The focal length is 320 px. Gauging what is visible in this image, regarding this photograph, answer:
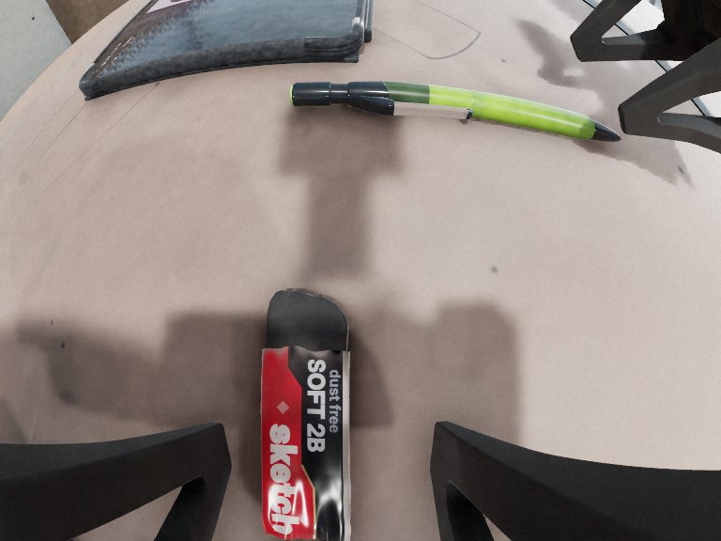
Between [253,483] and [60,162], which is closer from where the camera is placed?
[253,483]

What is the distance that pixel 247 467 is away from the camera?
0.07 m

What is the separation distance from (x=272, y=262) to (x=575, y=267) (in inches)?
3.93

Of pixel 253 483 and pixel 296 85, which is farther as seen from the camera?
pixel 296 85

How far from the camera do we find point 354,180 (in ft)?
0.34

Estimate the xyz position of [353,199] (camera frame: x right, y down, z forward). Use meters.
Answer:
(-0.002, -0.022, 0.100)

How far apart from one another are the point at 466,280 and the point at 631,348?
0.230 feet

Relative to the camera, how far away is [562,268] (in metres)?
0.09

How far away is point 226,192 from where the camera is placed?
0.331ft

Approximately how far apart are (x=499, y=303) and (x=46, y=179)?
21.3 cm

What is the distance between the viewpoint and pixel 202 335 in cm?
8.5

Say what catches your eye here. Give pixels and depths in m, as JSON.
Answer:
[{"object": "green mechanical pencil", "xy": [388, 96], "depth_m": 0.105}]

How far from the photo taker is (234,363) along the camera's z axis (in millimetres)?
83

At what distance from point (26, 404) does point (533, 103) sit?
239 mm

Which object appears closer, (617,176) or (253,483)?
(253,483)

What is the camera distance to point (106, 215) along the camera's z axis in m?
0.10

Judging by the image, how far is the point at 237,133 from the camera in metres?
0.11

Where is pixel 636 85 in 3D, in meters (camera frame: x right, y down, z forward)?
(0.192, -0.129, 0.140)
